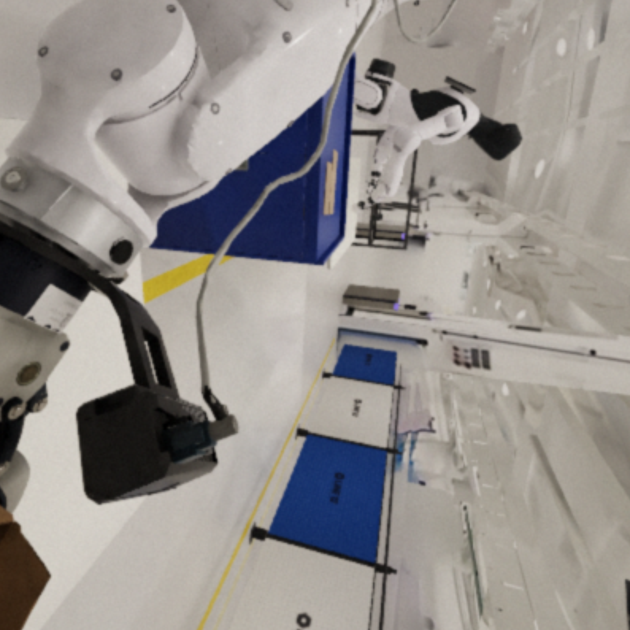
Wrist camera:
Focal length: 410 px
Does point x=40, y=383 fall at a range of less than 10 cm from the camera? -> no
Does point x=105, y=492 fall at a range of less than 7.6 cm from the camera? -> no
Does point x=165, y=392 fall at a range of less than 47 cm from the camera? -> yes
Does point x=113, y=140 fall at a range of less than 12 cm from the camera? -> no
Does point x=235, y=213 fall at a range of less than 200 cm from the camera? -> yes
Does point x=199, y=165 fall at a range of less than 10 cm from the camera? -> no
